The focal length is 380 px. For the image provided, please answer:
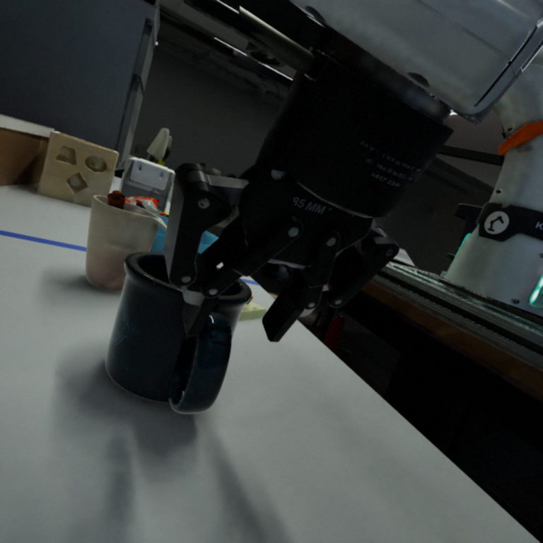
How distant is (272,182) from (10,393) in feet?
0.720

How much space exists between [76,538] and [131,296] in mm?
146

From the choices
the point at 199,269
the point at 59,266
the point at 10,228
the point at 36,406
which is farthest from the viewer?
the point at 10,228

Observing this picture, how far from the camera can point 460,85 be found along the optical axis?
0.089 meters

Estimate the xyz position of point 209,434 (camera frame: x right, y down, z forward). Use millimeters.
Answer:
(-44, 117, 270)

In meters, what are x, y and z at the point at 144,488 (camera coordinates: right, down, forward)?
(-0.071, 0.121, 0.210)

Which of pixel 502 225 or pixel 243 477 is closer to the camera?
pixel 243 477

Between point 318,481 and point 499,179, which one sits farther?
point 499,179

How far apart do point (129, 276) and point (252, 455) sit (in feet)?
0.510

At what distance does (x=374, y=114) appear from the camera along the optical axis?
0.143 metres

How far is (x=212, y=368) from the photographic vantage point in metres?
0.249

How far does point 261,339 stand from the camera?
0.467 metres

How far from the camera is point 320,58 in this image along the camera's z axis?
15.8 cm

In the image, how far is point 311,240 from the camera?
0.681 feet

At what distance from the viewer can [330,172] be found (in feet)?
0.518

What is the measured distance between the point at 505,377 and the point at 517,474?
0.417 m

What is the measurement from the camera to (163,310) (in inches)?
10.40
